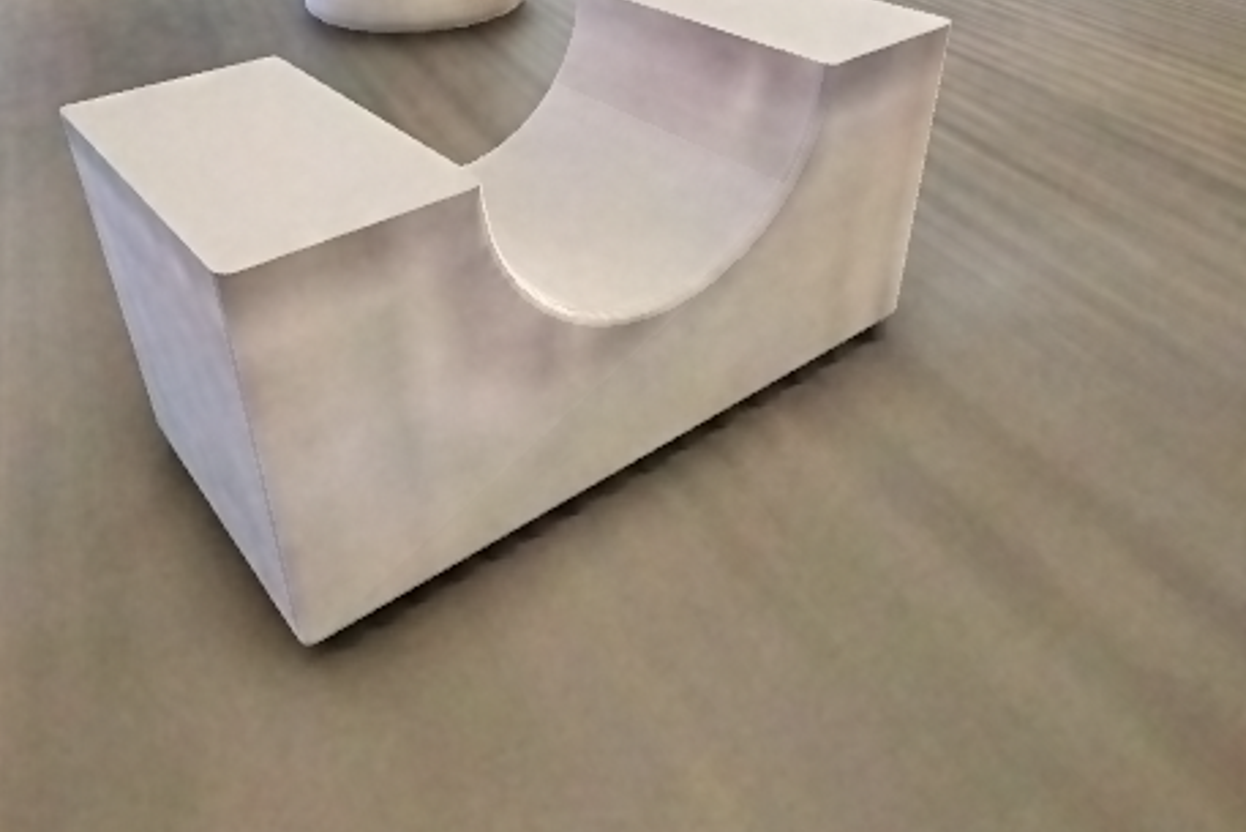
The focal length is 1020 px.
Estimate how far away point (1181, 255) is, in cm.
10.9
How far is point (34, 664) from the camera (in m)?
0.07
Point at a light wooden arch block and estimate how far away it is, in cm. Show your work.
Position in the image: (647, 287)
Opposite edges: (147, 388), (926, 142)
Size in pixels = sqrt((926 - 147)^2 + (388 - 142)^2) = 817 px
Actual size: about 6.4 cm
Depth = focal length * actual size / size in pixels = 1020 * 6.4 / 817 = 8.0 cm
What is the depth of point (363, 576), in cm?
6.6
